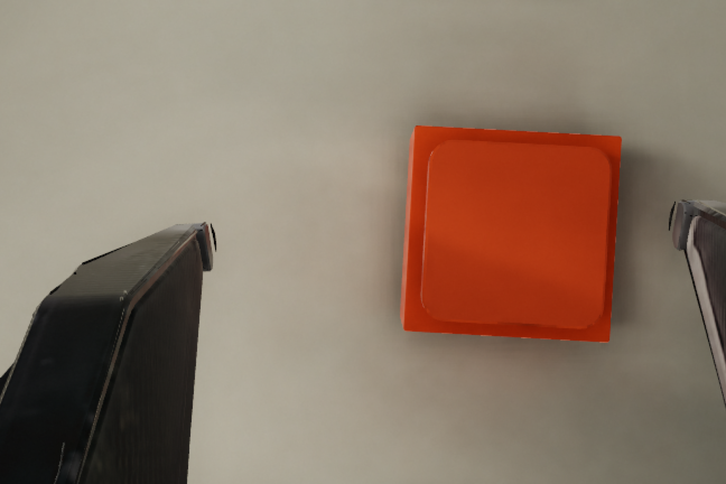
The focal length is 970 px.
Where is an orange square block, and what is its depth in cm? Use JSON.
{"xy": [551, 244], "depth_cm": 14.1}
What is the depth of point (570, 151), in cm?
14.1
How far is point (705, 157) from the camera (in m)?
0.166
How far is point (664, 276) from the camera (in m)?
0.166
